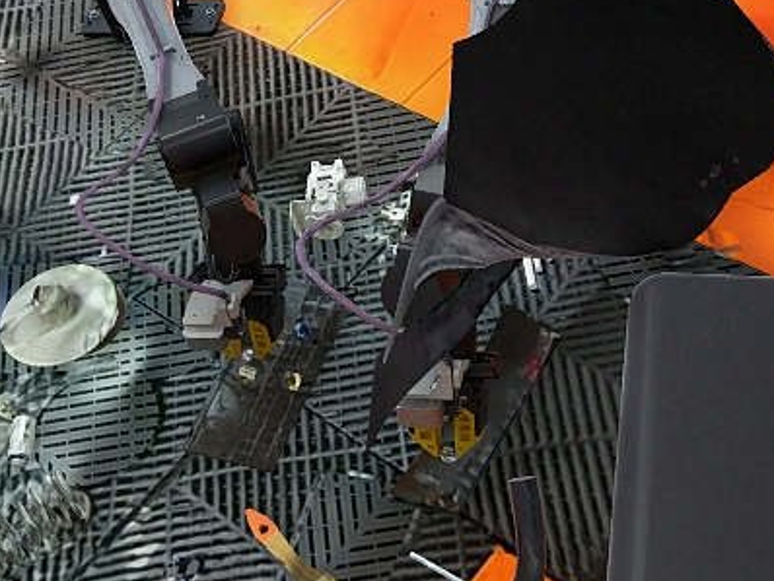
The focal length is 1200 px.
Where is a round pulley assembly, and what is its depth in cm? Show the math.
Pixel: (78, 323)
Edge pixels: (0, 335), (124, 294)
Span in pixels = √((124 - 0)² + (335 - 294)²) = 131 px
Actual span ≈ 14.3 cm
Distance from the camera = focal length × actual span / span in pixels = 1200 × 14.3 / 131 = 131.0 cm
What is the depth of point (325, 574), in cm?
114.1
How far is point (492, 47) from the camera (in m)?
0.909
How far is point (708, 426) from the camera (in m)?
0.735
